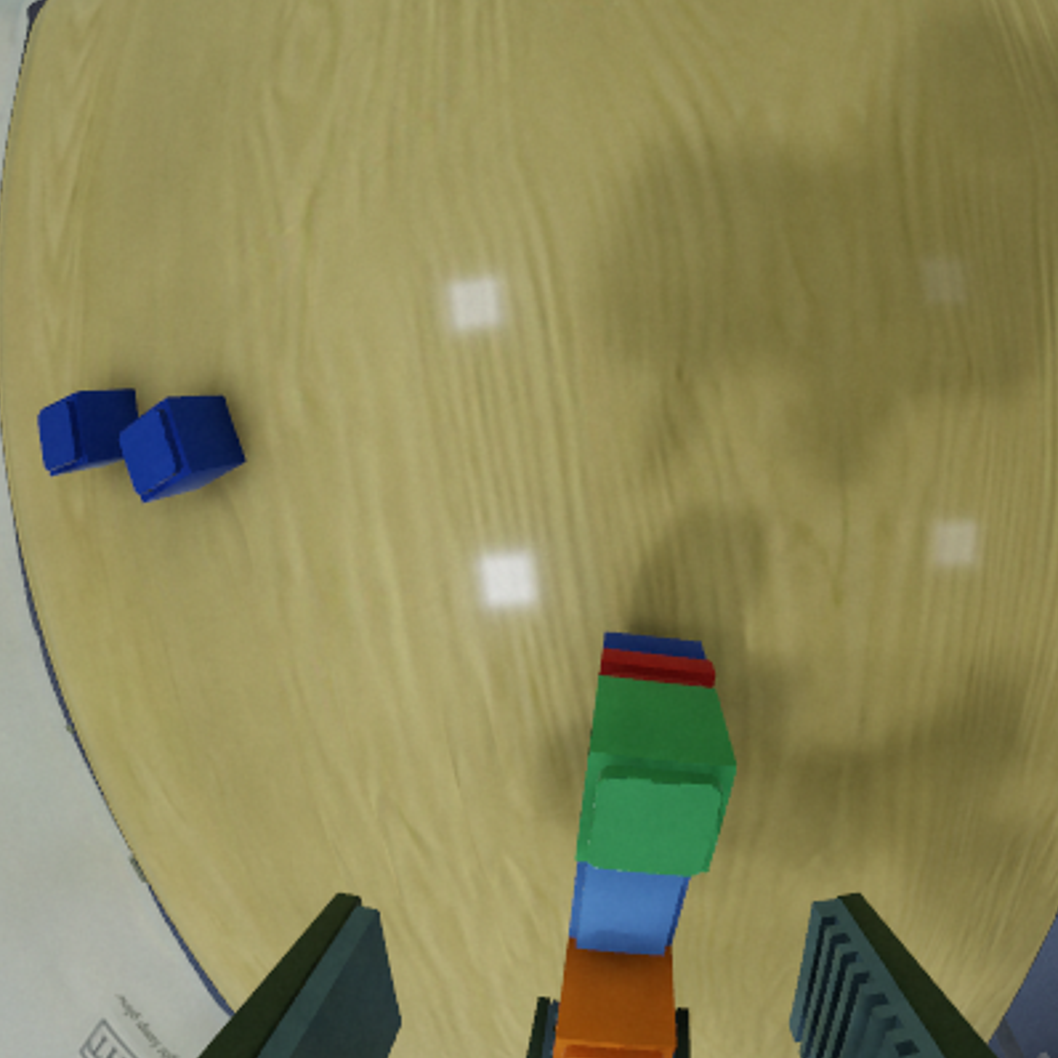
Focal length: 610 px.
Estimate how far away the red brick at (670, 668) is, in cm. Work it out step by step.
Physical size ≈ 3.2 cm
Opposite edges: (600, 661), (715, 674)
Size in pixels = √((715 − 600)² + (674 − 661)²) = 116 px
Depth = focal length × physical size / size in pixels = 610 × 3.2 / 116 = 16.8 cm
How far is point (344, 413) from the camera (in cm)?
22.4
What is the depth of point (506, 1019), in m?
0.309
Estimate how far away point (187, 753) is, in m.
0.271
